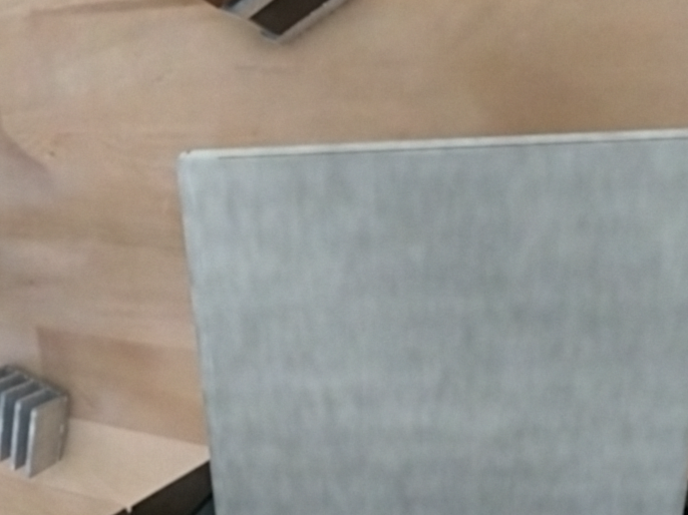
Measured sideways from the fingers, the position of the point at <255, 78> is 5.5 centimeters left.
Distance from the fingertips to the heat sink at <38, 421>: 21.4 centimeters.
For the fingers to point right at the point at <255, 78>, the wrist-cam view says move up.
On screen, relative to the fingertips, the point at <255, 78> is higher.
